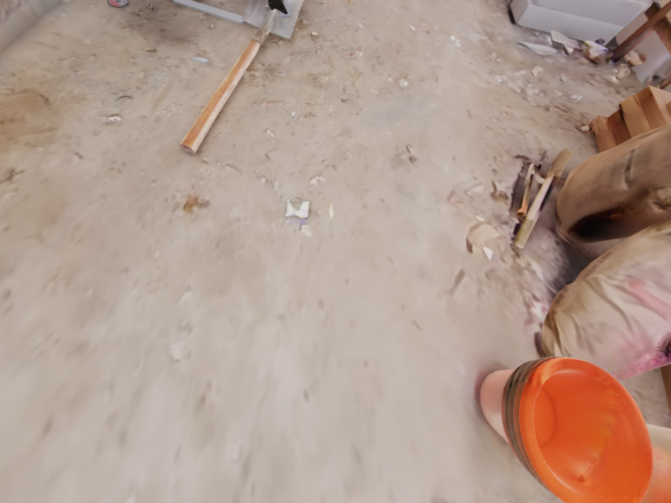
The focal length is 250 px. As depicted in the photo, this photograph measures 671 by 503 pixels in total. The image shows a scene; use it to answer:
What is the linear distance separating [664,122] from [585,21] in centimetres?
98.4

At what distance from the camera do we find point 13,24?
905 millimetres

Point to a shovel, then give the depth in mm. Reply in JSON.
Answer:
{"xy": [196, 136], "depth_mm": 854}

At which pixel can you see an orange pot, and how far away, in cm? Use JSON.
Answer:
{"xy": [577, 422], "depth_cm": 61.3}

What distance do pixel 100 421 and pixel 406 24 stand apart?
1.965 meters

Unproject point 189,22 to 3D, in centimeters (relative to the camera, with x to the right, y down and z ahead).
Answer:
(-63.2, -99.1, 109.5)

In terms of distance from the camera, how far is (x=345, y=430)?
0.645 m

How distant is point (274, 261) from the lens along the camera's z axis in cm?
78.0

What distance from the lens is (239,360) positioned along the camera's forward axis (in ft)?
2.204

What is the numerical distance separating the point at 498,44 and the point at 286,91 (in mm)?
1272

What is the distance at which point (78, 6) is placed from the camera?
3.378 ft

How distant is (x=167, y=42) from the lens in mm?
1035

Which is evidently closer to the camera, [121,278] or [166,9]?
[121,278]

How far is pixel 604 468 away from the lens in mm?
534

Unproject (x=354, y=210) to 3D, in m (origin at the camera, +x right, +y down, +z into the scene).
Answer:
(0.064, -0.139, 0.869)

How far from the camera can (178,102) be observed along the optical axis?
0.936 m

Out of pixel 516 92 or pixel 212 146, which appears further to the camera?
pixel 516 92

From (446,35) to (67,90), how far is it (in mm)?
1679

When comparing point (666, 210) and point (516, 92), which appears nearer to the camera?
point (666, 210)
